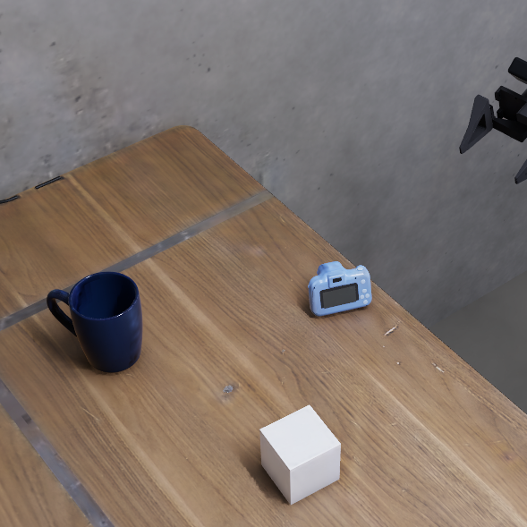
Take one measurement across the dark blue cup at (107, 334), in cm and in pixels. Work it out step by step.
True size ≈ 12.4 cm
Edge pixels: (84, 277), (122, 371)
Size in pixels = √((122 - 84)² + (371 - 277)²) = 101 px
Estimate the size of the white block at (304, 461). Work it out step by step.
True size ≈ 9.1 cm
Edge pixels: (281, 418), (319, 489)
Size in pixels = √((319 - 281)² + (489 - 418)²) = 81 px
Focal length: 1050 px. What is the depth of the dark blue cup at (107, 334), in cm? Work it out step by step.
Distance = focal length · true size / size in pixels = 1050 · 12.4 / 101 = 128.9 cm
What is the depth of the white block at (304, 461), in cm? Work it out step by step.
Distance = focal length · true size / size in pixels = 1050 · 9.1 / 81 = 118.0 cm
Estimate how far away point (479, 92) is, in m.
2.126
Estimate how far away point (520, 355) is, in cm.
248.1
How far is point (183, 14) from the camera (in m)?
1.554
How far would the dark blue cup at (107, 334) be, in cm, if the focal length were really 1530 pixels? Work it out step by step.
Distance = focal length · true size / size in pixels = 1530 · 12.4 / 101 = 187.8 cm
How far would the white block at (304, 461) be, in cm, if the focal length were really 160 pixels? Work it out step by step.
Distance = focal length · true size / size in pixels = 160 · 9.1 / 81 = 18.0 cm
